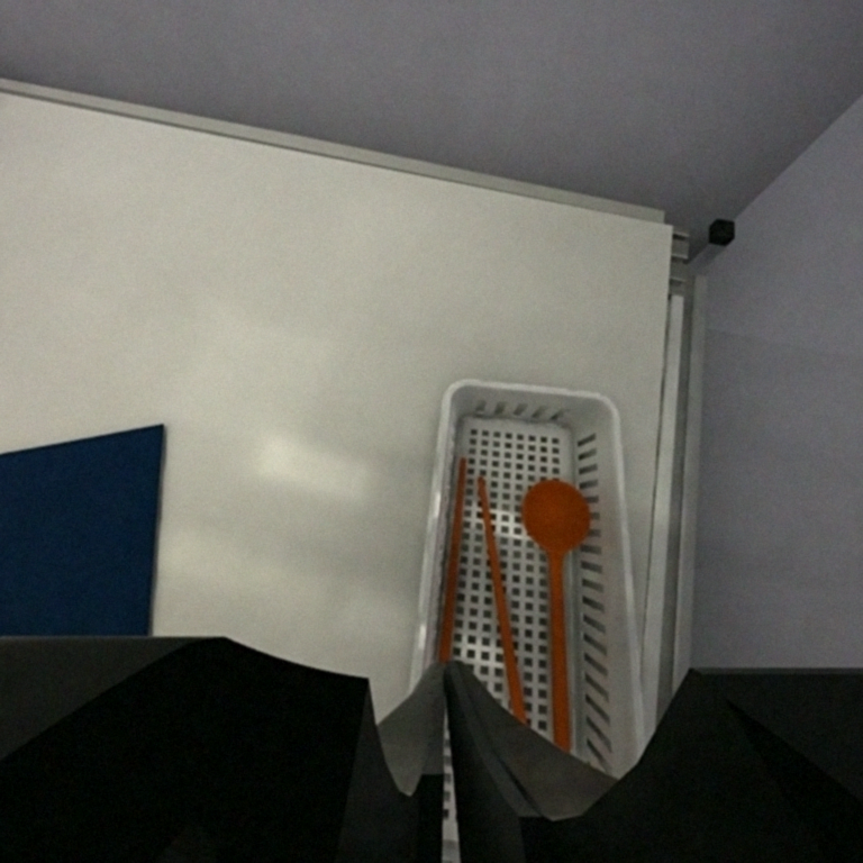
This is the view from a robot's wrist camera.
jaw alignment to the small white basket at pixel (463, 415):
2.0 centimetres right / 5.6 centimetres up
sideways move to the orange spoon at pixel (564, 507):
8.5 centimetres right
EE vertical move in image to aim at pixel (259, 288):
up
claw tip to the orange chopstick located at (501, 610) distance:
9.1 centimetres
pixel (15, 434) sideways distance from gripper:
33.0 centimetres left
pixel (626, 737) vertical displacement from end effector boresight, wrist camera:
7.7 centimetres down
the orange spoon distance along gripper axis:
9.6 centimetres
pixel (626, 737) L-R distance from jaws:
8.7 centimetres right
